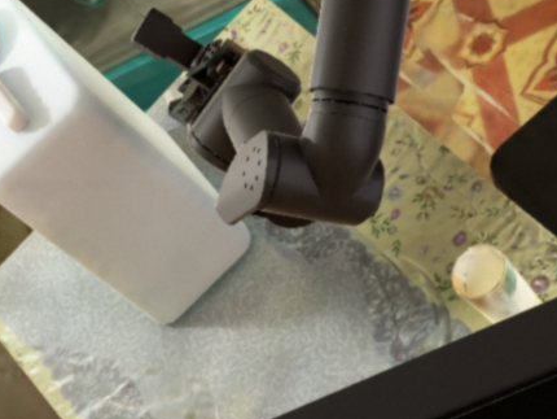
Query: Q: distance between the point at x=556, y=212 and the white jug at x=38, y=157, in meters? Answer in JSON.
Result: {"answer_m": 0.91}
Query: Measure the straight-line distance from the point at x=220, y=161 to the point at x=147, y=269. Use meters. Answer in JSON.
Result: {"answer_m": 0.37}
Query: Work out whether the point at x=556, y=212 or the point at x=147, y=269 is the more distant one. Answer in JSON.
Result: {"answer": "point at x=556, y=212"}
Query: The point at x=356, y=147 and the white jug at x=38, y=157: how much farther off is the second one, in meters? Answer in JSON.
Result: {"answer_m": 0.42}
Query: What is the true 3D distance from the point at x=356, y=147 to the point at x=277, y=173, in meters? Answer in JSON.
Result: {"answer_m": 0.08}
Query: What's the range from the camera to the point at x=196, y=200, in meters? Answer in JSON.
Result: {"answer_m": 2.41}
